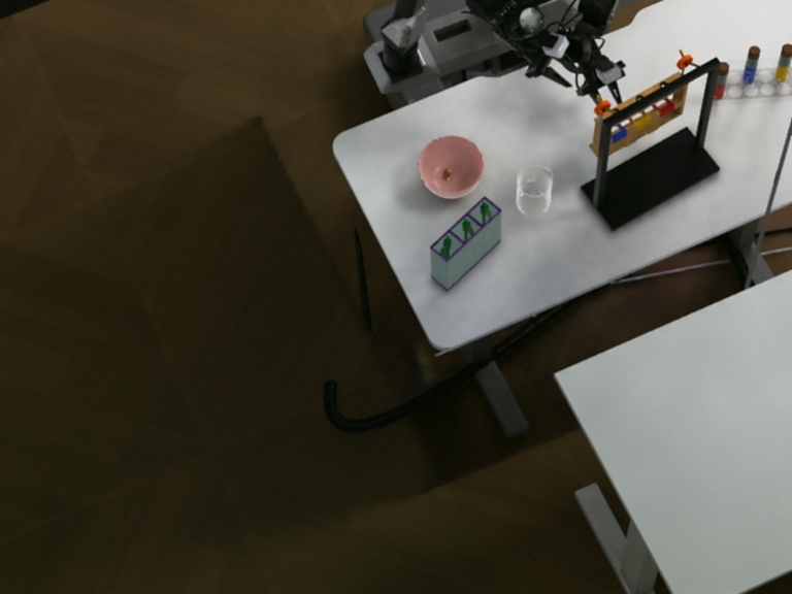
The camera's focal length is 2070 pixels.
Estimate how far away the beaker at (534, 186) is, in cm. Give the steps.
Physical size ≈ 11.8 cm
Opposite edges: (534, 165), (534, 216)
Size in the image = 216 − 165 = 51 px
Distance from the camera = focal length × physical size ÷ size in the image = 2070 × 11.8 ÷ 51 = 478.9 cm
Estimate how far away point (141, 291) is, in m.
5.402
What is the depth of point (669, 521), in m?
4.290
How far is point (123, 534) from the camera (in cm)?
511.1
